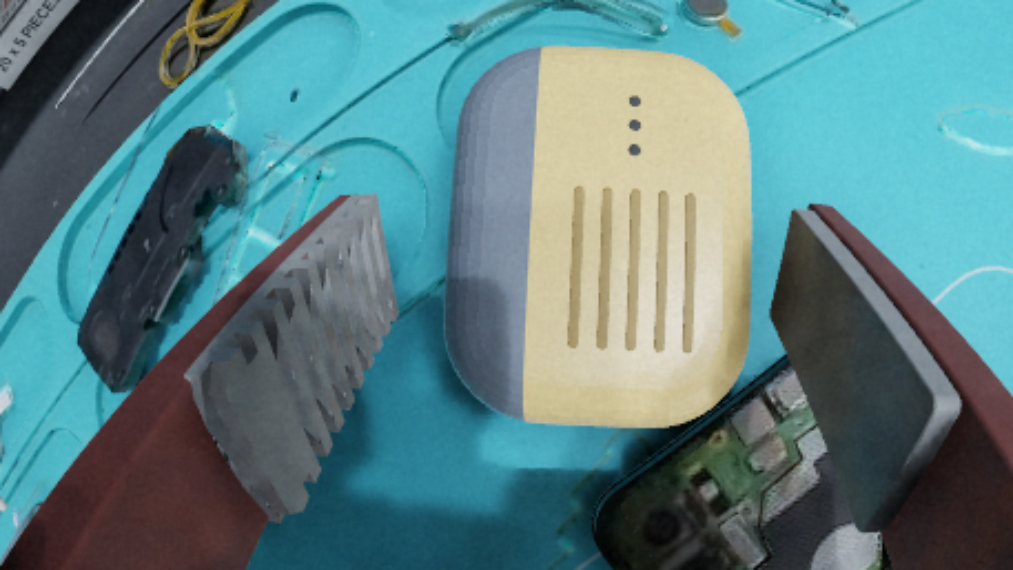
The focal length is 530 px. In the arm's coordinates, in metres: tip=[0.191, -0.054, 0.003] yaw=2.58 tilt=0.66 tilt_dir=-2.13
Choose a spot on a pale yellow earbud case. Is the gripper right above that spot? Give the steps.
Pale yellow earbud case: pixel (628, 185)
Spot straight below the gripper: (584, 266)
Gap right in the image ≈ 0.007 m
Gap up in the image ≈ 0.010 m
Image right, in the arm's axes = (cos(yaw), sin(yaw)) = (cos(2.58), sin(2.58)) = (-0.846, 0.533)
Image up, in the arm's axes = (-sin(yaw), cos(yaw)) = (-0.533, -0.846)
Move = gap right · image right + gap up · image up = 0.007 · (-0.846, 0.533) + 0.010 · (-0.533, -0.846) = (-0.011, -0.005) m
Goal = tip + move = (0.191, -0.054) + (-0.011, -0.005) = (0.180, -0.059) m
Distance to move = √((-0.011)² + (-0.005)²) = 0.012 m
Lined up (within 0.02 m)? 0.012 < 0.02, so yes
